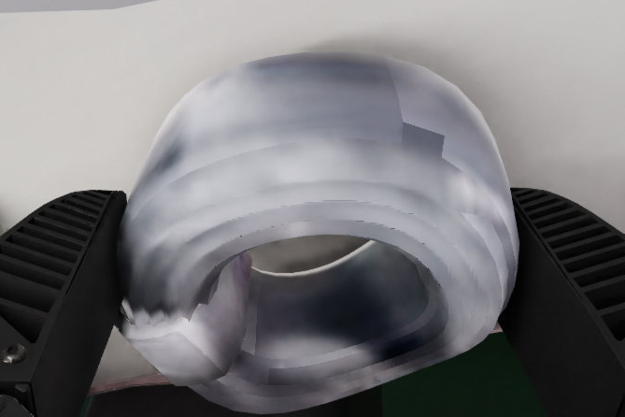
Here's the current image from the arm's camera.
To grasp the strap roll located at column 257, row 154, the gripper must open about 0.08 m.
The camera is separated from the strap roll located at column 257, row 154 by 0.13 m.
